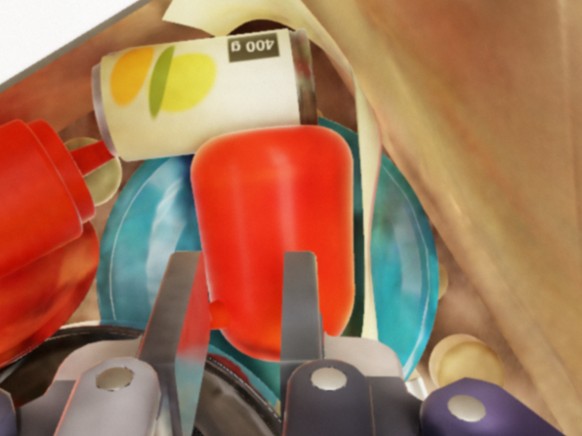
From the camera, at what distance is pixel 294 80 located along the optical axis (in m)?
0.160

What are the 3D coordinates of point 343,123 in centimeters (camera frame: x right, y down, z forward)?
(1.7, -3.1, 20.7)

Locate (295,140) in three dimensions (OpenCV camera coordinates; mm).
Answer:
(1, -18, 149)

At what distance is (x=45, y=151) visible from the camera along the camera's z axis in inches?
6.46

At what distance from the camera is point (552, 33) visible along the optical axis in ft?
0.237

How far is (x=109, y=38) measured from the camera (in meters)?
0.169

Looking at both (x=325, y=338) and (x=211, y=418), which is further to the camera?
(x=211, y=418)

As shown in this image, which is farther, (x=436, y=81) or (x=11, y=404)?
(x=436, y=81)

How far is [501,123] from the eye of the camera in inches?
4.01

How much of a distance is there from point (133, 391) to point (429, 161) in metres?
0.100

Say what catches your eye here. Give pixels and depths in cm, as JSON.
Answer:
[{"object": "pale yellow curved sheet", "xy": [202, 14], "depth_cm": 18.3}, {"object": "toy fruit tin", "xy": [191, 110], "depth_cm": 16.1}]

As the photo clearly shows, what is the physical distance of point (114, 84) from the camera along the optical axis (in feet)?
0.527

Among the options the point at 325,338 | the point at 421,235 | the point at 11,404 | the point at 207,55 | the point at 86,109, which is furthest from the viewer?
the point at 86,109

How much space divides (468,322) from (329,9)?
4.19 inches

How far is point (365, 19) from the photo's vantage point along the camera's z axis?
0.460 feet

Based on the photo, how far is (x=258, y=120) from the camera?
0.164m

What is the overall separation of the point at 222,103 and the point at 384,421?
97 millimetres

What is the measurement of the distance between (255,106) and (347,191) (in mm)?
32
